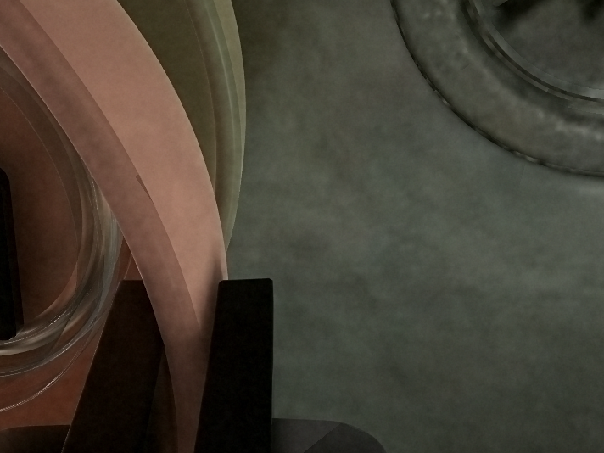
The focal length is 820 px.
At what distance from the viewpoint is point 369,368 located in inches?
9.64

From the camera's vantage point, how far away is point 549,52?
20.7 centimetres

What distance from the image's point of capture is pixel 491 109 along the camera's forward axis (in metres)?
0.21

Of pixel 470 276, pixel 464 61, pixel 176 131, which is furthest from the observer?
pixel 470 276

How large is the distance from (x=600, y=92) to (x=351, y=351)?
0.10 metres

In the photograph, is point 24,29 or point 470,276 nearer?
point 24,29

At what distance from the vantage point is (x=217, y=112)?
0.14 metres

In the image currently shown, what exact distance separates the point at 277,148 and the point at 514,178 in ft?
0.20

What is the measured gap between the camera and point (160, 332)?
0.09 m

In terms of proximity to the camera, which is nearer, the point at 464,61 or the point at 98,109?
the point at 98,109

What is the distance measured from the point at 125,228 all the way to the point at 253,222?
14.6 cm

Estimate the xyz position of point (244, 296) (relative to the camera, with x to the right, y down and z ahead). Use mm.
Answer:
(-7, 8, 99)

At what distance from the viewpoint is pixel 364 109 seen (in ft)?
0.69

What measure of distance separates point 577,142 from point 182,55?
0.10 meters

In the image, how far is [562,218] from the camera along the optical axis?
0.21 m

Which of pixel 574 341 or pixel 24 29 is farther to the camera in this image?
pixel 574 341

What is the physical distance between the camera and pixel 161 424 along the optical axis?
8.6 cm

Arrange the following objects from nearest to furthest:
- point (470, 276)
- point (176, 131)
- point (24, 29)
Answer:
point (24, 29) < point (176, 131) < point (470, 276)

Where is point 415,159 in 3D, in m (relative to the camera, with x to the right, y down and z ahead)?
(0.029, -0.018, 0.215)

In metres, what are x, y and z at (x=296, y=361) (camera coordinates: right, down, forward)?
(-0.002, 0.041, 0.249)

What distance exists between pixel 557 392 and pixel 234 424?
0.589 ft

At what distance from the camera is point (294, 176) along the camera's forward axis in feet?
0.73

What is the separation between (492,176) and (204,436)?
0.15 metres
